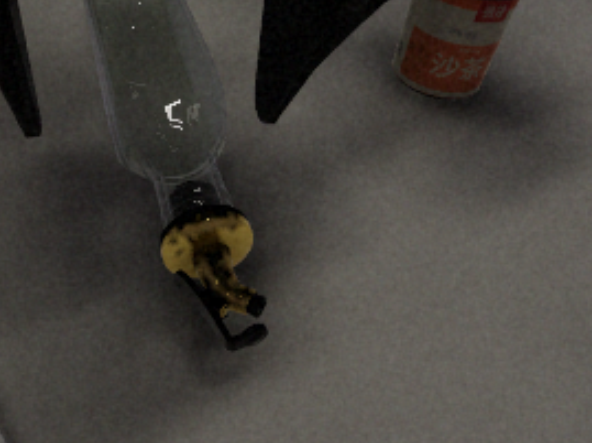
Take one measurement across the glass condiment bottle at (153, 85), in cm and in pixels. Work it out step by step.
Real size ≈ 5.4 cm
Opposite edges: (101, 96), (217, 73)
Size in the image = √((217 - 101)² + (96 - 73)²) = 118 px
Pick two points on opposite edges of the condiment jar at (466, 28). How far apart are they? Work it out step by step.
Real size ≈ 6.0 cm
Opposite edges: (407, 10), (501, 39)
Size in the image = √((501 - 407)² + (39 - 10)²) = 98 px
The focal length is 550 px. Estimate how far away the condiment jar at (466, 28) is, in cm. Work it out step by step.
Depth = focal length · real size / size in the image = 550 · 6.0 / 98 = 33.7 cm
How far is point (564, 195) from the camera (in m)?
0.306
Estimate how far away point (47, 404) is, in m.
0.191
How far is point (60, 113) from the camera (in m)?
0.306
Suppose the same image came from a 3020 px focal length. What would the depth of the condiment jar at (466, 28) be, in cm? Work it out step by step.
Depth = focal length · real size / size in the image = 3020 · 6.0 / 98 = 184.9 cm
